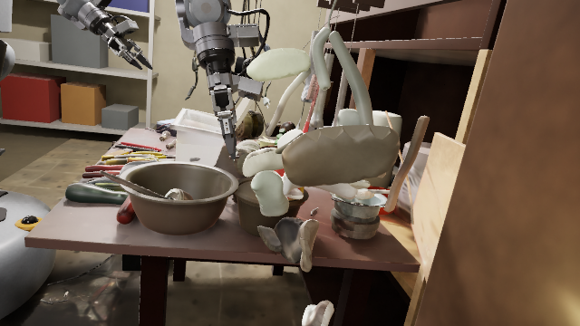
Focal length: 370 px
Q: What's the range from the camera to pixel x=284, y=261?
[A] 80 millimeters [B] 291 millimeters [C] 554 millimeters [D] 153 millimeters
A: [C]
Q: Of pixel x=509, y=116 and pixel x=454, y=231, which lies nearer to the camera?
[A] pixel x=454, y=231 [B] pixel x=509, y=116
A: [B]
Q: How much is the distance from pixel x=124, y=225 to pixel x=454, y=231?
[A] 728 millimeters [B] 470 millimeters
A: [B]
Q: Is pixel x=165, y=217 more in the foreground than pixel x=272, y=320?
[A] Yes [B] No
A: [A]
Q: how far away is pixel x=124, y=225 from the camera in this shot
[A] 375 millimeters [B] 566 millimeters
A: [B]
